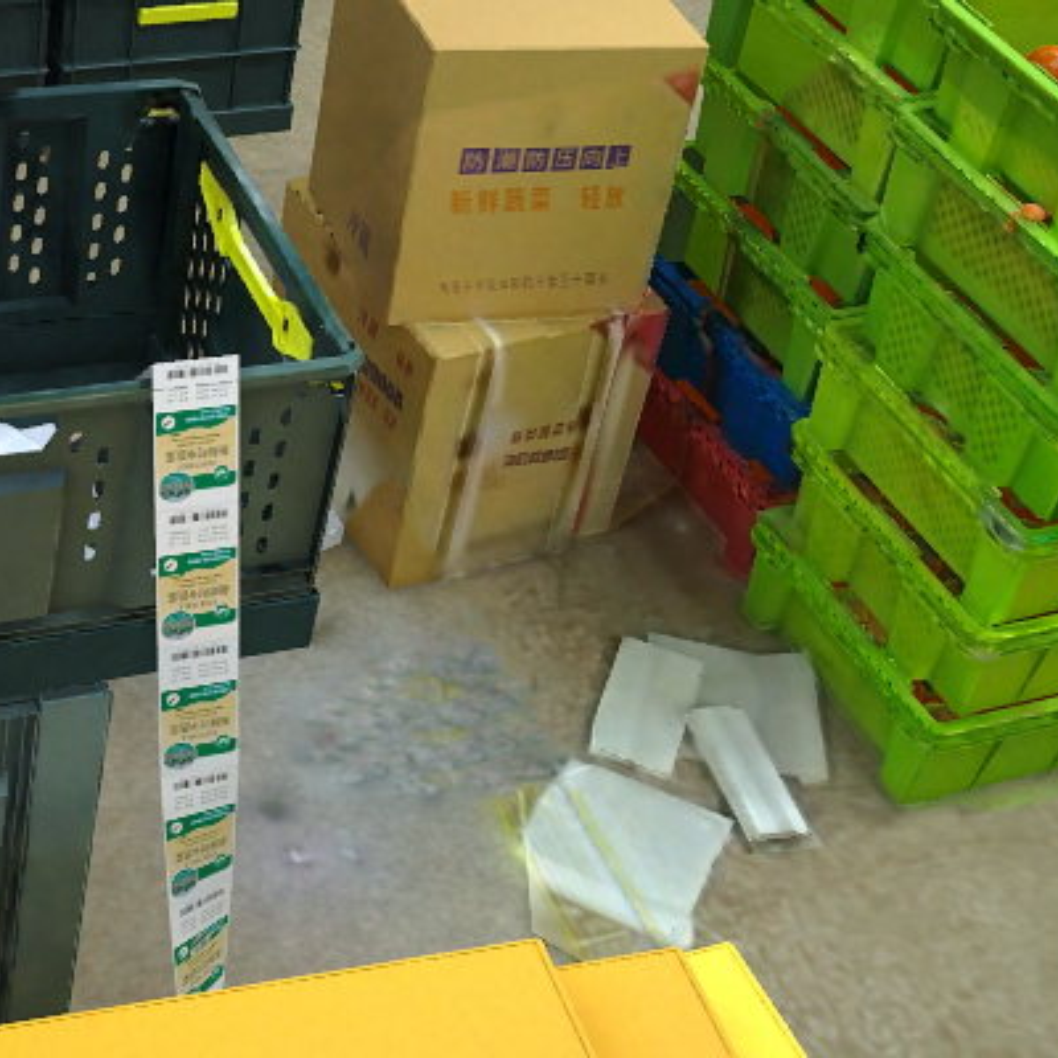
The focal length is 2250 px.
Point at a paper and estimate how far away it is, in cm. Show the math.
Pixel: (620, 831)
Edges: (526, 837), (692, 905)
Apparent size = sqrt((692 - 526)^2 + (905 - 837)^2) = 179 px
Physical size: about 19.7 cm
Depth = focal length * physical size / apparent size = 2250 * 19.7 / 179 = 247.6 cm
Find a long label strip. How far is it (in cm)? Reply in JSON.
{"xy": [181, 622], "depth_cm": 165.2}
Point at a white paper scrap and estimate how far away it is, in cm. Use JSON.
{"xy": [781, 681], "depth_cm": 279.0}
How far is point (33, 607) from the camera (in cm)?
166.5
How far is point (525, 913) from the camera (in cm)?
245.6
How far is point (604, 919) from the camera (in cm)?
245.9
